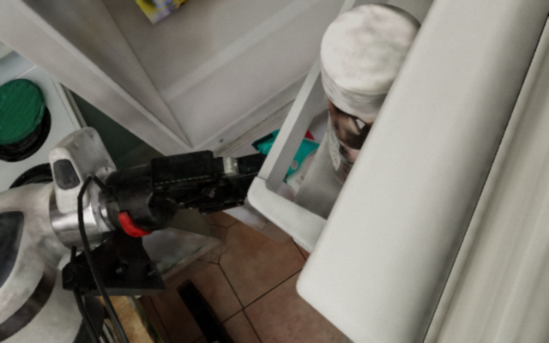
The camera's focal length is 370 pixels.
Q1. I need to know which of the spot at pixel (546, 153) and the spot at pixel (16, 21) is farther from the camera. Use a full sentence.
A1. Comparing the spot at pixel (16, 21) and the spot at pixel (546, 153), the more distant object is the spot at pixel (16, 21).

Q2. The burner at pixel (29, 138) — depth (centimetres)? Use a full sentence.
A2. The distance between the camera and the burner at pixel (29, 138) comes out to 100.9 centimetres.

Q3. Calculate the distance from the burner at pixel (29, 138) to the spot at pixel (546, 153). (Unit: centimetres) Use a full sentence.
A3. The segment joining the burner at pixel (29, 138) and the spot at pixel (546, 153) has a length of 117.4 centimetres.

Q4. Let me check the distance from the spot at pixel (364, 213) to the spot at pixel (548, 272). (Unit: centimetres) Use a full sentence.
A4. The direct distance between the spot at pixel (364, 213) and the spot at pixel (548, 272) works out to 5.9 centimetres.

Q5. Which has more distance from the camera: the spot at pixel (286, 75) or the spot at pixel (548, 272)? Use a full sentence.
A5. As for the spot at pixel (548, 272) and the spot at pixel (286, 75), the farther away is the spot at pixel (286, 75).

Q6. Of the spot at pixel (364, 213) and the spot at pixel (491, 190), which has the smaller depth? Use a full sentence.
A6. From the camera's viewpoint, the closer of the spot at pixel (364, 213) and the spot at pixel (491, 190) is the spot at pixel (491, 190).

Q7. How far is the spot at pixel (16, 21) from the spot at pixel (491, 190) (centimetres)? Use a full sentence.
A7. Between the spot at pixel (16, 21) and the spot at pixel (491, 190), the distance is 37.7 centimetres.

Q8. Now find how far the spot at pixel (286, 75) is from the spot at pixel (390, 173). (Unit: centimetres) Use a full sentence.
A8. The direct distance between the spot at pixel (390, 173) and the spot at pixel (286, 75) works out to 56.0 centimetres.

